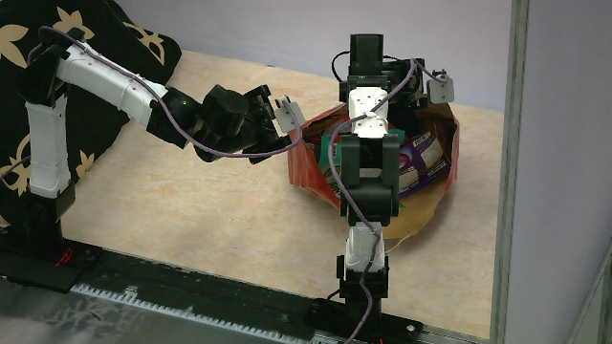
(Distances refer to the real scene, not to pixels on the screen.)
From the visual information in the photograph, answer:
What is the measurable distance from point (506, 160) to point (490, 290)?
0.76 m

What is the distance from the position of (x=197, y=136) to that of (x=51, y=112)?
27.2 centimetres

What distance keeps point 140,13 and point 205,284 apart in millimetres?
942

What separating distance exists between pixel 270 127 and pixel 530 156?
1.957 ft

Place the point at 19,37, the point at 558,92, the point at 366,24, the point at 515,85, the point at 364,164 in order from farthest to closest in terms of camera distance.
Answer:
the point at 366,24 > the point at 19,37 > the point at 364,164 > the point at 558,92 > the point at 515,85

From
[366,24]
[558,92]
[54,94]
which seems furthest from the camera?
[366,24]

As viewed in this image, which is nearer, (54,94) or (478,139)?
(54,94)

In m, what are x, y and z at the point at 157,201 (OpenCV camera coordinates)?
(-0.282, 0.055, 3.447)

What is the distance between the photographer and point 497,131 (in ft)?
11.95

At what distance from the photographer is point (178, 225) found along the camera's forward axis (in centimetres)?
338.2

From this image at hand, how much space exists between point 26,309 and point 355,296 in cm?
58.2

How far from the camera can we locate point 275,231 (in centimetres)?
336.2

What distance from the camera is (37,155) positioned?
315.8 cm

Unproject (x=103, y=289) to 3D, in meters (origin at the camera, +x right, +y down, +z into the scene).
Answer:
(-0.358, 0.207, 3.218)

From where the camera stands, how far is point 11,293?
3210 mm

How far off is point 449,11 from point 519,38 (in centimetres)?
130.4

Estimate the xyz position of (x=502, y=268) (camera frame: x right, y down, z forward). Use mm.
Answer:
(280, 137, 2596)

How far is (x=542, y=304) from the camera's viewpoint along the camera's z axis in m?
2.91

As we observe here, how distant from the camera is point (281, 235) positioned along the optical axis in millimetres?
3352

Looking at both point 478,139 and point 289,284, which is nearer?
point 289,284

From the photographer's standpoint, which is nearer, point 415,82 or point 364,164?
point 364,164

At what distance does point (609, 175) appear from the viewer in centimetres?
326.8

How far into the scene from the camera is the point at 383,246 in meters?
3.04
